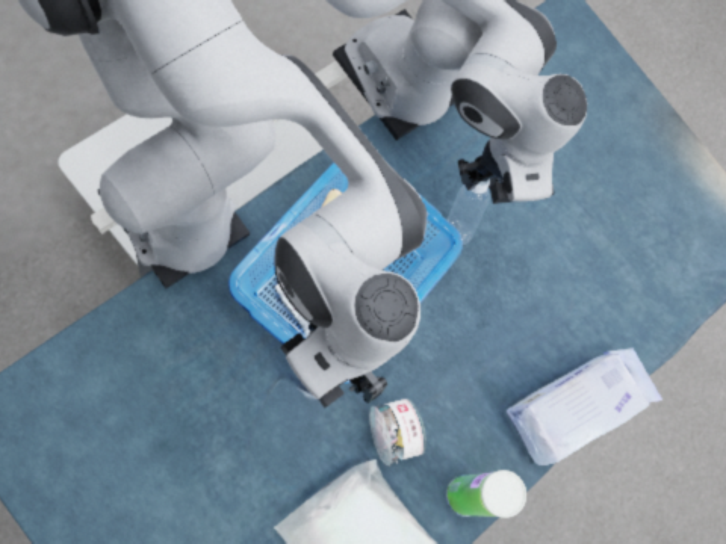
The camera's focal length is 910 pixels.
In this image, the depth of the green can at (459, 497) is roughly 1.47 metres.
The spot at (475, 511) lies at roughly 1.42 metres from the camera.
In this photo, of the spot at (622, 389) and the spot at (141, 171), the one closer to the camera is the spot at (141, 171).
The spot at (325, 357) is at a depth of 1.04 metres.
